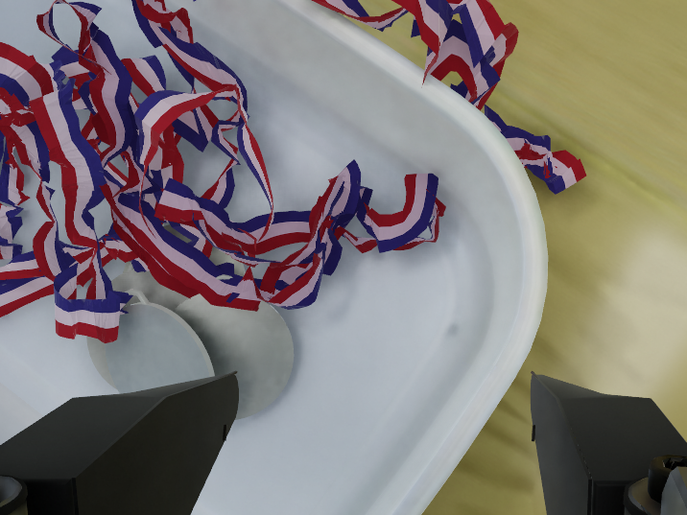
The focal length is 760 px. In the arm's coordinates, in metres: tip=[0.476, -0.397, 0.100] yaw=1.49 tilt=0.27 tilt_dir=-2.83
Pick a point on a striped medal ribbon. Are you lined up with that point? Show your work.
Striped medal ribbon: at (53, 129)
Where the gripper would land: (438, 361)
Gap right in the picture ≈ -0.089 m
Gap up in the picture ≈ 0.058 m
Picture right, in the arm's axes = (cos(yaw), sin(yaw)) = (cos(1.49), sin(1.49)) = (0.081, 0.997)
Picture up, in the arm's axes = (-sin(yaw), cos(yaw)) = (-0.997, 0.081)
Move = gap right × picture right + gap up × picture up = -0.089 × (0.081, 0.997) + 0.058 × (-0.997, 0.081) = (-0.065, -0.084) m
New position = tip + move = (0.476, -0.397) + (-0.065, -0.084) = (0.411, -0.481) m
Length of the move = √((-0.065)² + (-0.084)²) = 0.106 m
Lined up (within 0.02 m)? 0.106 ≥ 0.02, so no
